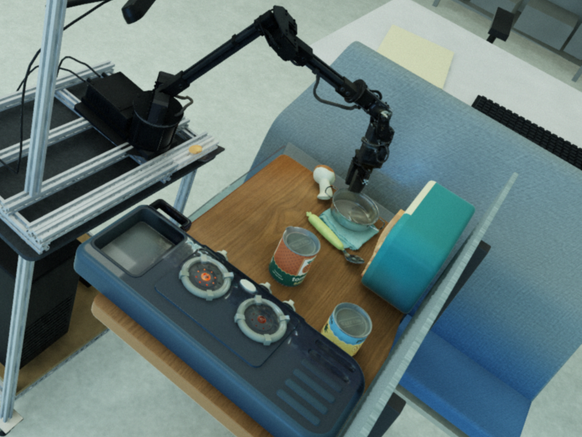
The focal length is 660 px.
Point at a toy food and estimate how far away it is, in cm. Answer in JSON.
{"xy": [321, 175], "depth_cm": 135.3}
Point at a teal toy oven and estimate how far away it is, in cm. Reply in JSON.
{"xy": [416, 258], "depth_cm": 108.6}
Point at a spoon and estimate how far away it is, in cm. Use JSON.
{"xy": [326, 230], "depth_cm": 125.5}
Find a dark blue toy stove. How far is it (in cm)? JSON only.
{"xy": [259, 331], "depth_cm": 98.2}
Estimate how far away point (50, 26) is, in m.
0.92
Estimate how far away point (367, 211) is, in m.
1.34
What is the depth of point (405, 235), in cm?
109.7
